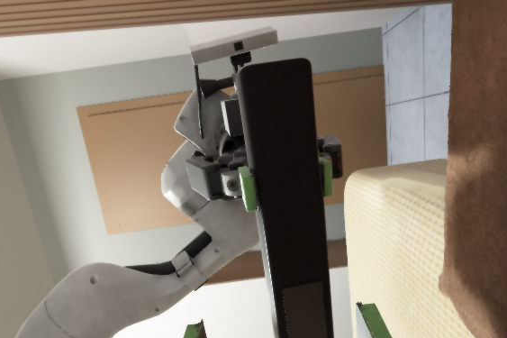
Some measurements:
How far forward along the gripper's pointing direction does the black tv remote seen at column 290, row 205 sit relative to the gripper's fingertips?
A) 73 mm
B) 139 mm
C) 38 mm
A) 73 mm

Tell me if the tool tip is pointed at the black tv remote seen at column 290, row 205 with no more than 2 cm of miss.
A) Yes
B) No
B) No

